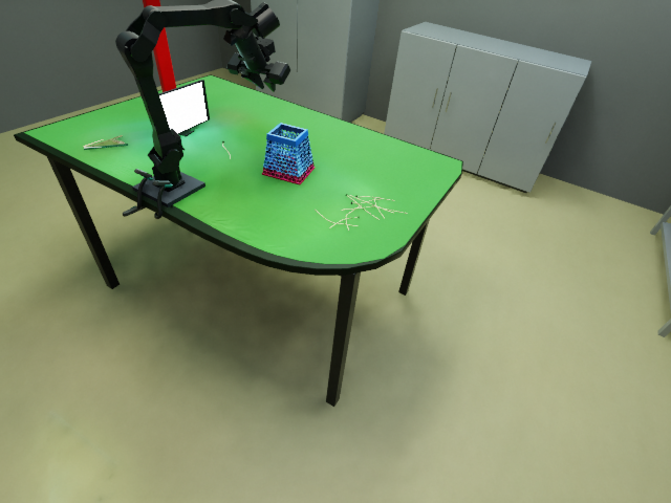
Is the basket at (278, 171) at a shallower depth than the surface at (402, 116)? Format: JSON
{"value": true}

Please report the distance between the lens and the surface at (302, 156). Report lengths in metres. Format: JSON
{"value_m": 1.22}

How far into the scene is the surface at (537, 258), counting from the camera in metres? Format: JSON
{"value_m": 2.24}

